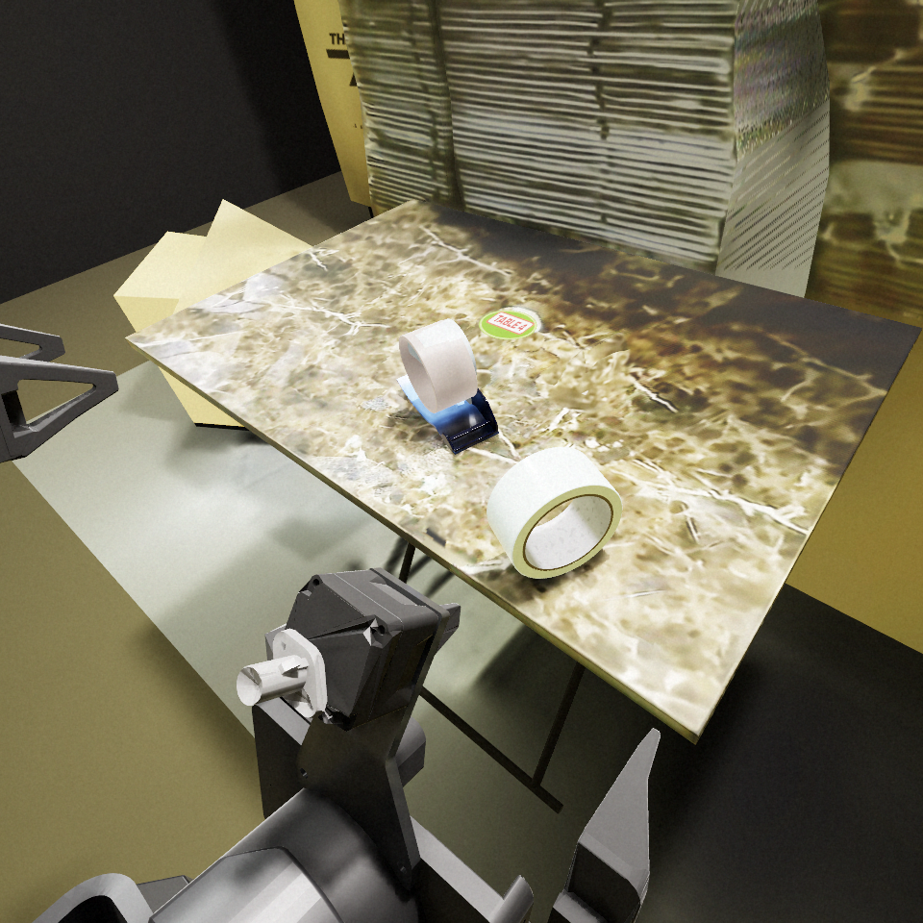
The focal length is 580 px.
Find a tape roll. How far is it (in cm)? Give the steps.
Location: (600, 517)
Endpoints: (501, 545), (604, 477)
Size in pixels = sqrt((604 - 501)**2 + (545 - 477)**2) = 123 px
Real size ~ 9.4 cm
Depth = focal length * real size / size in pixels = 580 * 9.4 / 123 = 44.3 cm
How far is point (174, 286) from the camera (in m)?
1.574
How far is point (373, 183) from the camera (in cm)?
127.9
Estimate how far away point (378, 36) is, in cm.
103.3
